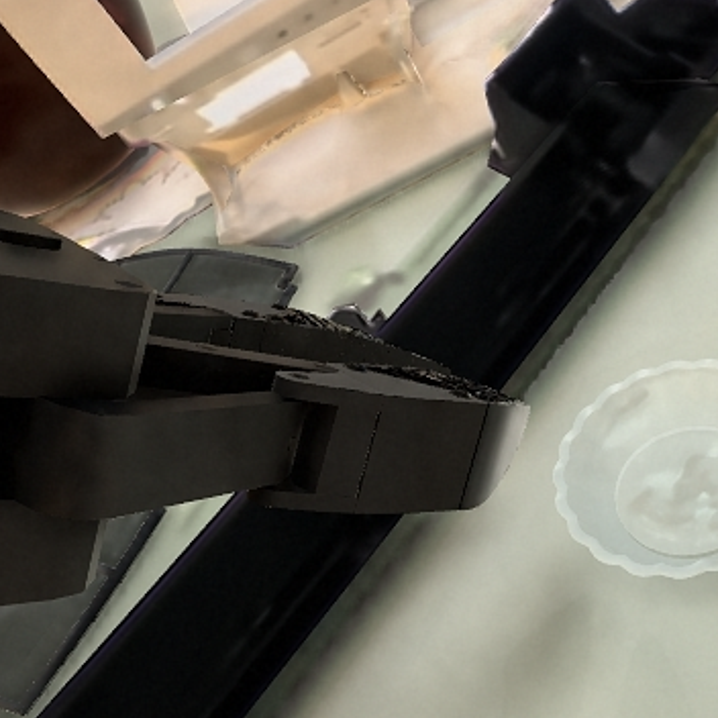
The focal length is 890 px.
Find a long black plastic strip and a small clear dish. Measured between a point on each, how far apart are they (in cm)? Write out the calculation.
Long black plastic strip: pixel (627, 78), depth ≈ 42.2 cm
Small clear dish: pixel (698, 457), depth ≈ 31.1 cm
Difference across the image ≈ 16.8 cm
Depth difference = 42.2 − 31.1 = 11.1 cm
Straight-line distance = √(difference across the image² + depth difference²) = √(16.8² + 11.1²) = 20.1 cm
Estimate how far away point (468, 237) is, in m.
0.372
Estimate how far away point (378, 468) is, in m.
0.187
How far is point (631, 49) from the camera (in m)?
0.427
